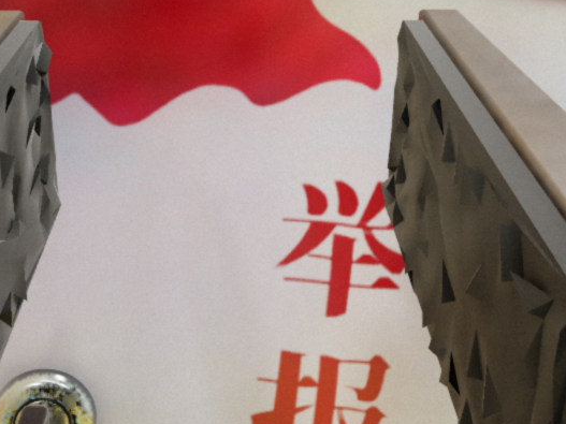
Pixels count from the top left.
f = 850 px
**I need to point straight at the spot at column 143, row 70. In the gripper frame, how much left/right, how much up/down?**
left: 1.7 centimetres / down: 2.2 centimetres

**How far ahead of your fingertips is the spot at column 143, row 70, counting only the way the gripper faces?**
about 7.6 centimetres

